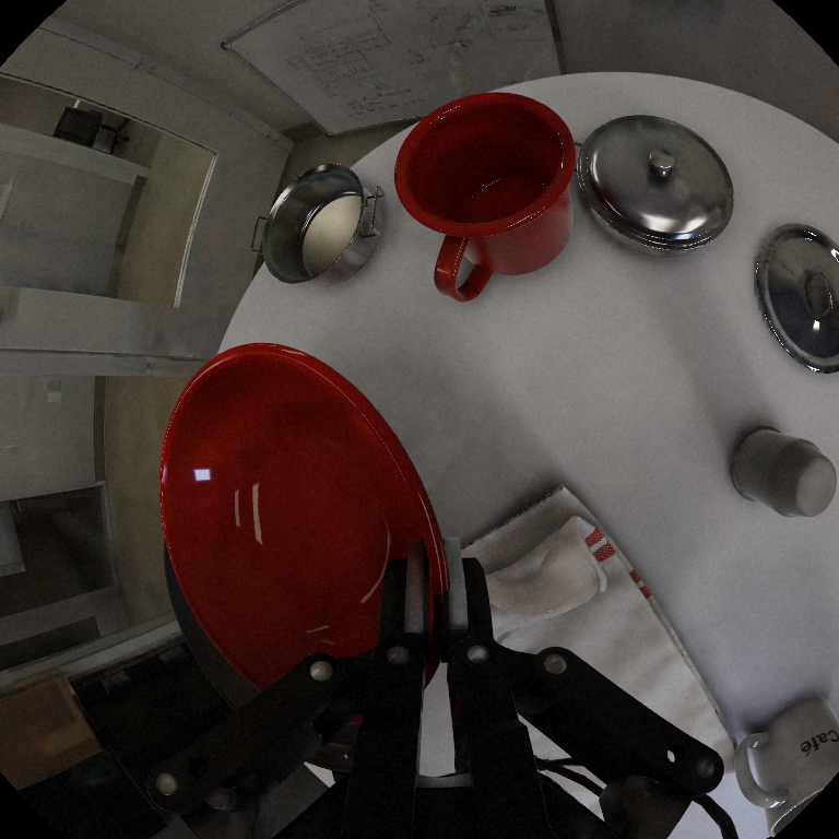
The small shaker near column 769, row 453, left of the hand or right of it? right
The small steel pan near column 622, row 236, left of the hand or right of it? right
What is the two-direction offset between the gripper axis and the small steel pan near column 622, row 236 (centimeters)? right by 11.3, up by 10.9
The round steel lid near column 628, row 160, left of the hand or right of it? right
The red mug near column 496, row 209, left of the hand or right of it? right
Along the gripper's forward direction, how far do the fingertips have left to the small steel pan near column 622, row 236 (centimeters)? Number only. 12.0
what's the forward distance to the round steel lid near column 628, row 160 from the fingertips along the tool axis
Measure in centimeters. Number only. 11.7
